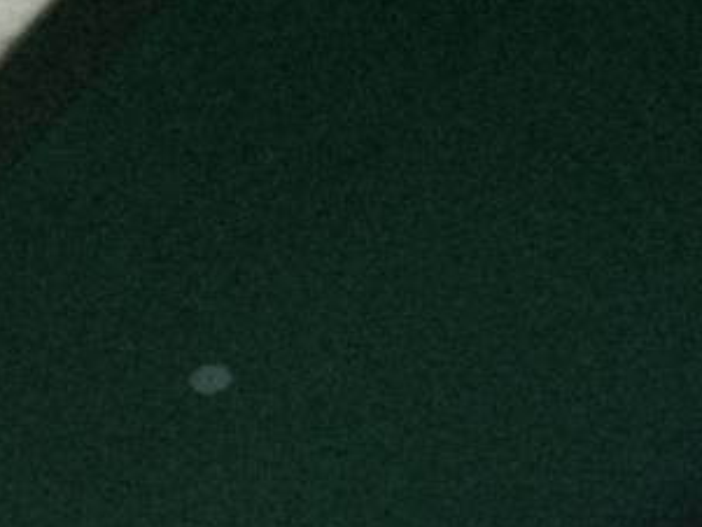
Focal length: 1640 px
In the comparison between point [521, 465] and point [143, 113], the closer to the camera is point [143, 113].
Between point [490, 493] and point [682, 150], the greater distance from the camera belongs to point [490, 493].
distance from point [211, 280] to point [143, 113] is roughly 3.0cm
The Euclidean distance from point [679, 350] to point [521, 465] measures 3.2cm.
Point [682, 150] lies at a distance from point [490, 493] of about 7.3cm.
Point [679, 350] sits 24.9cm from the camera.
